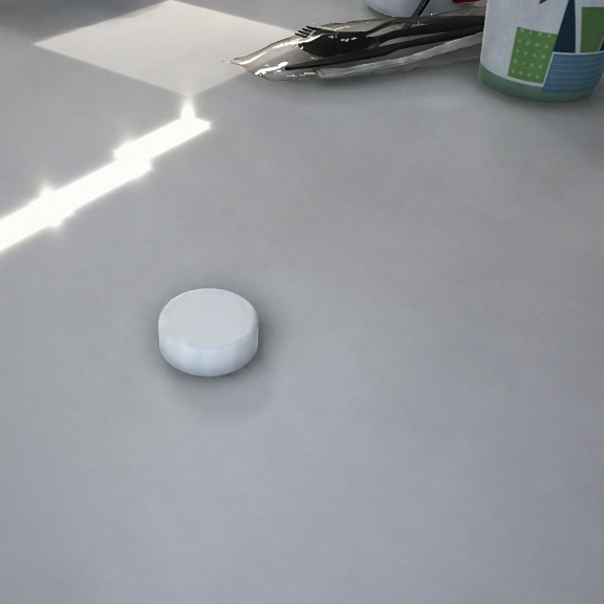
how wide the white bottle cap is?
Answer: Approximately 1.1 in.
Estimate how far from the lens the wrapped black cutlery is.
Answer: Approximately 14.7 in.
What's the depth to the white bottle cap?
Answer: Approximately 7.8 in.
